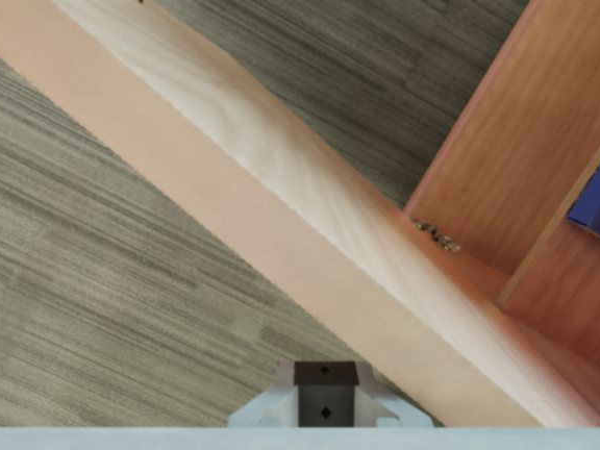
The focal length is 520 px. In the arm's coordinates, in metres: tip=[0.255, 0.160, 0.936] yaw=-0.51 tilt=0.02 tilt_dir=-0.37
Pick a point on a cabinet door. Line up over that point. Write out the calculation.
Cabinet door: at (216, 111)
Going straight down, the gripper lands at: (298, 147)
Gap right in the image: about -0.034 m
Gap up in the image: about 0.084 m
Image right, in the arm's axes = (cos(yaw), sin(yaw)) = (cos(-0.51), sin(-0.51)) = (0.873, -0.488)
Image up, in the arm's axes = (-sin(yaw), cos(yaw)) = (0.488, 0.873)
Move = gap right * image right + gap up * image up = -0.034 * (0.873, -0.488) + 0.084 * (0.488, 0.873) = (0.011, 0.090) m
Goal = tip + move = (0.255, 0.160) + (0.011, 0.090) = (0.266, 0.250) m
Distance to move = sqrt(0.011^2 + 0.090^2) = 0.091 m
Lined up already (within 0.02 m)? 0.091 >= 0.02, so no
